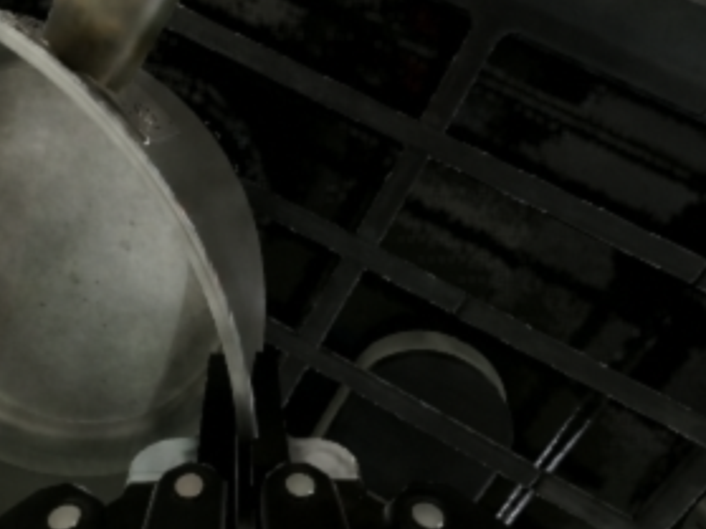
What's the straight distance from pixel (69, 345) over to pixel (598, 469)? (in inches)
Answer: 10.4 inches
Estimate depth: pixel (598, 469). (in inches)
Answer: 13.2 inches
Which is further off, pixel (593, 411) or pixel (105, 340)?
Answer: pixel (593, 411)
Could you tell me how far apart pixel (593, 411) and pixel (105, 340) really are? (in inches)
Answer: 9.3 inches
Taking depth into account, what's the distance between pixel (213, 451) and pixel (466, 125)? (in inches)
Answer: 7.4 inches
